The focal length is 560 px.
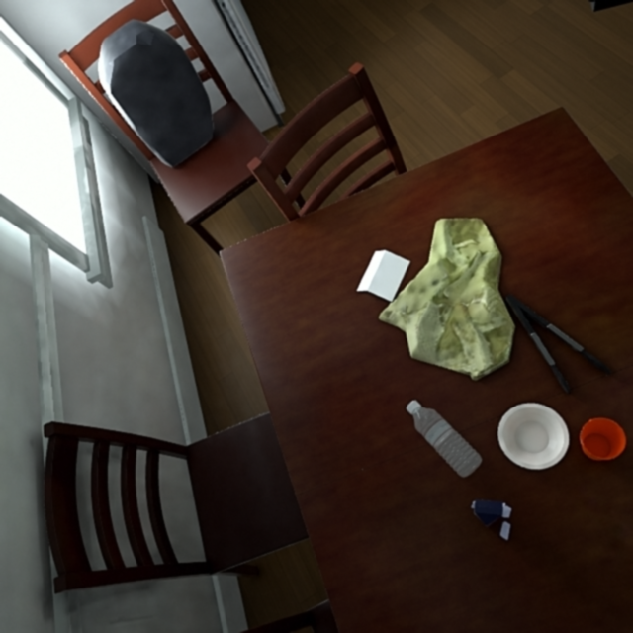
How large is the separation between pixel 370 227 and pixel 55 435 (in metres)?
0.96

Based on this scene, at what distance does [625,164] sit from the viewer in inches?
86.05

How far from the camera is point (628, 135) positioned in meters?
2.23

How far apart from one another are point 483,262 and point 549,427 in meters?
0.42

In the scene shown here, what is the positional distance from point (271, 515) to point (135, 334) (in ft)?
2.95

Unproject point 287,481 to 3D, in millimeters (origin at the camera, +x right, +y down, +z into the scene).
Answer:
(-86, 485, 1643)

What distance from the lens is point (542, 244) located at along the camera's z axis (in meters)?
1.36

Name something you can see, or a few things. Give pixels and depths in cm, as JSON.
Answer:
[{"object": "orange cup", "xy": [613, 438], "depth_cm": 112.7}, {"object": "white round dish", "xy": [548, 439], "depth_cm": 118.8}, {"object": "clear plastic water bottle", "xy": [455, 447], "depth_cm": 118.6}, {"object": "yellow-green cloth", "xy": [464, 281], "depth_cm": 137.5}, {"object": "chair", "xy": [243, 498], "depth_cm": 166.3}]

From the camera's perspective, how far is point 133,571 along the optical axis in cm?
134.4

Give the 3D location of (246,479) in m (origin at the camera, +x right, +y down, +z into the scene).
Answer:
(-0.210, 0.491, 1.684)

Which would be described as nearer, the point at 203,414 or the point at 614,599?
the point at 614,599

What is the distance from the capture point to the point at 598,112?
2.31 metres

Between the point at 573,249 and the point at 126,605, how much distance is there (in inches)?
56.57

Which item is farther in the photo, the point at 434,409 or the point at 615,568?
the point at 434,409

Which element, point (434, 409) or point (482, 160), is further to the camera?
point (482, 160)

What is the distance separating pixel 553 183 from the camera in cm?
141.7

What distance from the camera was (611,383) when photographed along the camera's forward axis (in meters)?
1.20

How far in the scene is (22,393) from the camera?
1.41m
